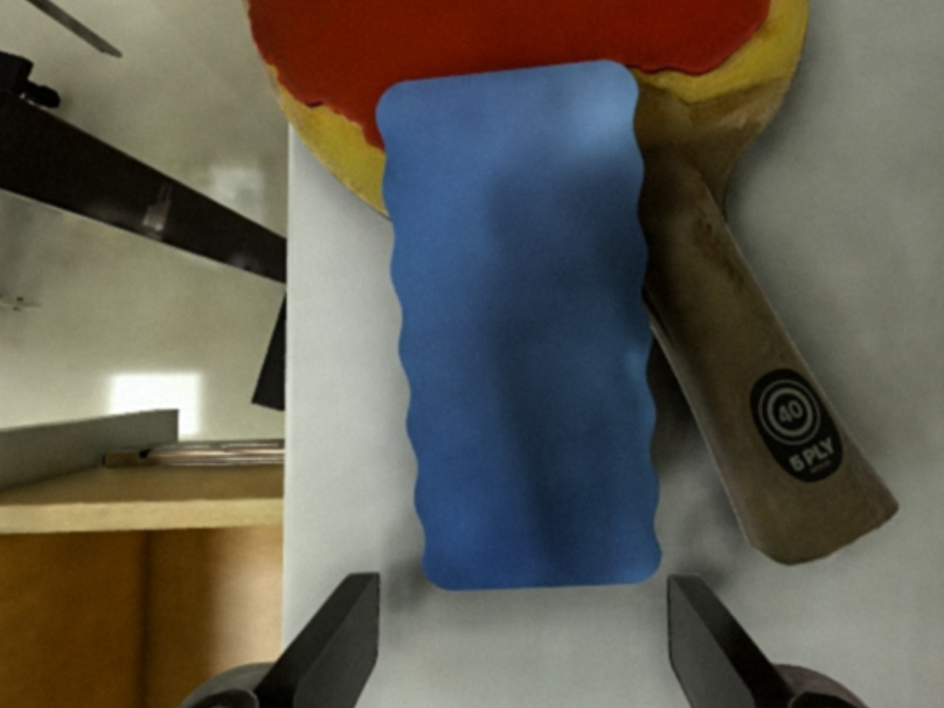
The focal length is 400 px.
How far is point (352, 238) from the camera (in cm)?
11.2
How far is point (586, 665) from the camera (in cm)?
10.6
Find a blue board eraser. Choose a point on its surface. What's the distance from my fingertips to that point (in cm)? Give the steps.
Where the fingertips would meet: at (523, 595), depth ≈ 10.6 cm
Blue board eraser: at (479, 271), depth ≈ 8.0 cm
Ahead = object depth − fingertip depth = 8.0 − 10.6 = -2.6 cm
Right of the fingertips ≈ -0.9 cm
Down from the fingertips ≈ -8.3 cm
Straight-line distance = √(ahead² + right² + down²) = √((-2.6)² + (-0.9)² + (-8.3)²) = 8.7 cm
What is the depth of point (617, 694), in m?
0.105
